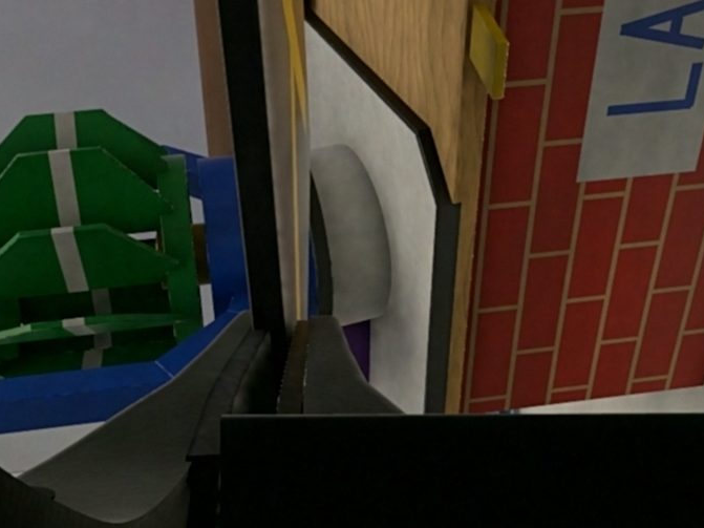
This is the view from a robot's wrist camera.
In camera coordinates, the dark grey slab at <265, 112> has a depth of 0.113 metres.
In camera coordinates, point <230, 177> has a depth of 0.314 metres.
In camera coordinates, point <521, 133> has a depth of 0.286 metres.
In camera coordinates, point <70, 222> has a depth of 0.299 metres.
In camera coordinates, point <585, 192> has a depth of 0.303 metres.
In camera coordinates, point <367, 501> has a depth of 0.034 metres.
